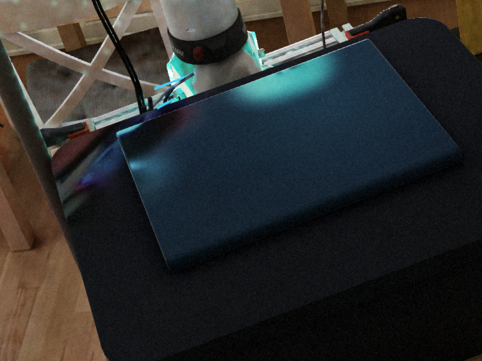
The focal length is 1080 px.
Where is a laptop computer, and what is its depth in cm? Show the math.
Position in the image: (313, 121)
Edge pixels: (142, 202), (417, 97)
Size in the image = sqrt((417 - 142)^2 + (202 - 97)^2) = 294 px
Physical size: about 35.8 cm
Depth = focal length * physical size / size in the image = 1080 * 35.8 / 294 = 131.5 cm
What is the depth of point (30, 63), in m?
2.556
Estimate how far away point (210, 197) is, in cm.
127.4
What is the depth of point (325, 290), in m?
1.151
